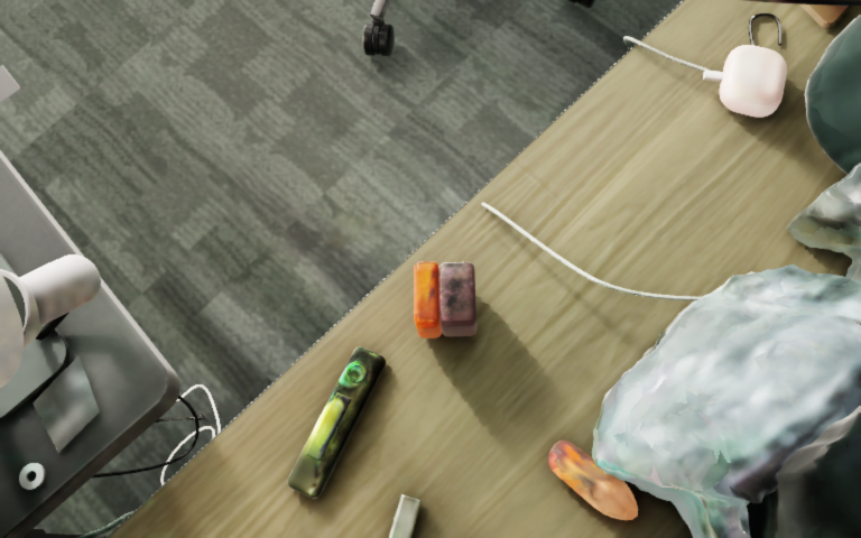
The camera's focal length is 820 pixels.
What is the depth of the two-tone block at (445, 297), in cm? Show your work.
Real size: about 5.2 cm
Edges: (445, 263), (445, 335)
Apparent size = 335 - 263 = 72 px
Distance from the camera = focal length * real size / apparent size = 820 * 5.2 / 72 = 59.2 cm
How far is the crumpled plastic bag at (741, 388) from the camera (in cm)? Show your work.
Real size: about 18.4 cm
Edges: (653, 495), (836, 275)
Apparent size = sqrt((836 - 653)^2 + (495 - 275)^2) = 286 px
Distance from the camera = focal length * real size / apparent size = 820 * 18.4 / 286 = 52.8 cm
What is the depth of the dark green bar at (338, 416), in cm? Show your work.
Real size: about 11.1 cm
Edges: (301, 492), (372, 350)
Apparent size = sqrt((372 - 301)^2 + (492 - 350)^2) = 159 px
Distance from the camera = focal length * real size / apparent size = 820 * 11.1 / 159 = 57.2 cm
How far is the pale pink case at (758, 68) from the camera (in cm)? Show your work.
Real size: about 5.0 cm
Edges: (735, 48), (783, 89)
Apparent size = sqrt((783 - 735)^2 + (89 - 48)^2) = 63 px
Distance from the camera = focal length * real size / apparent size = 820 * 5.0 / 63 = 65.1 cm
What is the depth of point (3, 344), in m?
0.506
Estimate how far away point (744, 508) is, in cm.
47.7
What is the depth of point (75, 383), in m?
0.600
